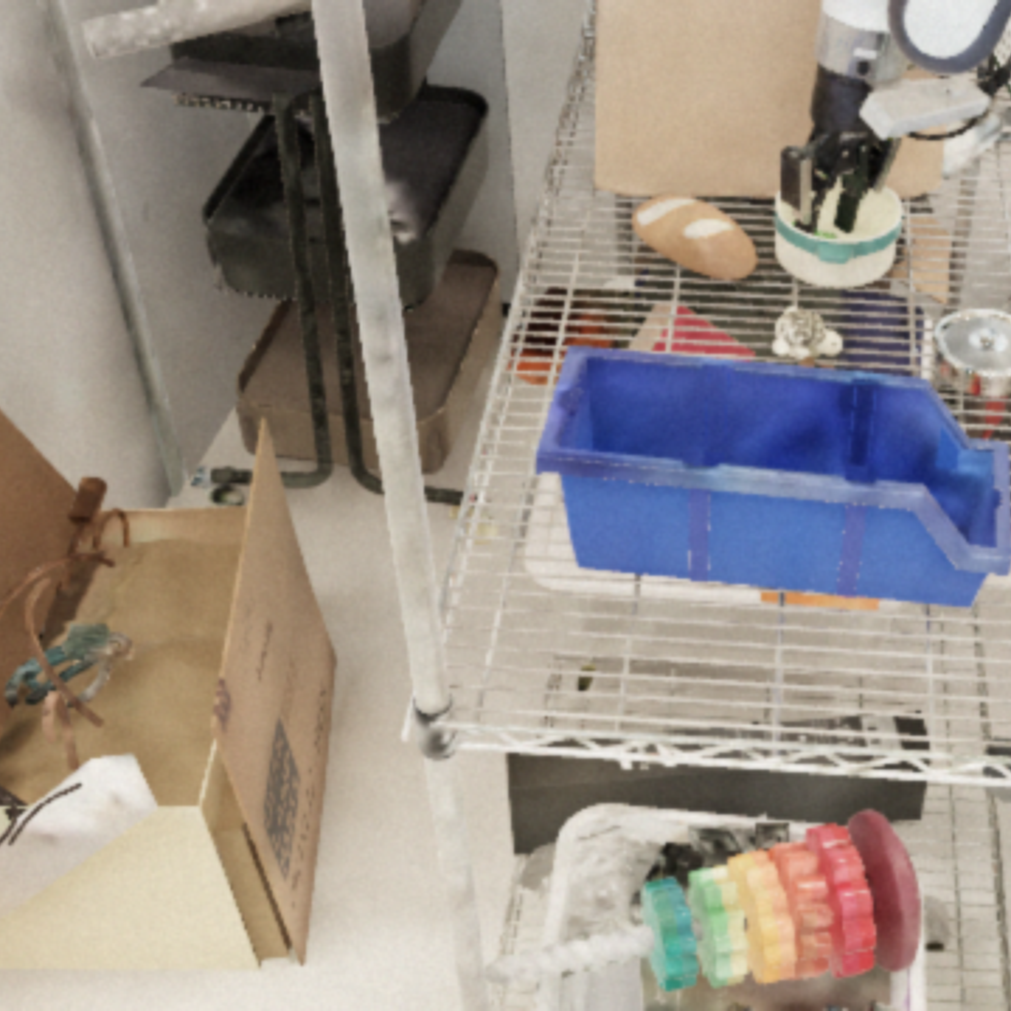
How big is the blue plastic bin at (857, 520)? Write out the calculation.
Actual size ≈ 37.3 cm
Edges: (536, 452), (1010, 500)
Apparent size = sqrt((1010 - 536)^2 + (500 - 452)^2) = 476 px
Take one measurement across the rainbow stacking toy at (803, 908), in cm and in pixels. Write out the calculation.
Actual size ≈ 12.4 cm
Edges: (792, 842), (816, 976)
Apparent size = sqrt((816 - 792)^2 + (976 - 842)^2) = 136 px
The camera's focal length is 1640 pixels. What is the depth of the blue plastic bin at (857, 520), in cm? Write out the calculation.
Distance = focal length * actual size / apparent size = 1640 * 37.3 / 476 = 128.5 cm
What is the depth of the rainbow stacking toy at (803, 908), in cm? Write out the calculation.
Distance = focal length * actual size / apparent size = 1640 * 12.4 / 136 = 149.5 cm
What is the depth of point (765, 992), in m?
1.602
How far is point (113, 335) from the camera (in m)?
2.173
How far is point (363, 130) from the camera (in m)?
0.871
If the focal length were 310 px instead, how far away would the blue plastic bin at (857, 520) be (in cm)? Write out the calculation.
Distance = focal length * actual size / apparent size = 310 * 37.3 / 476 = 24.3 cm
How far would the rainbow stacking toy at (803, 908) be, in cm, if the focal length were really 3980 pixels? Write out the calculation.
Distance = focal length * actual size / apparent size = 3980 * 12.4 / 136 = 362.9 cm
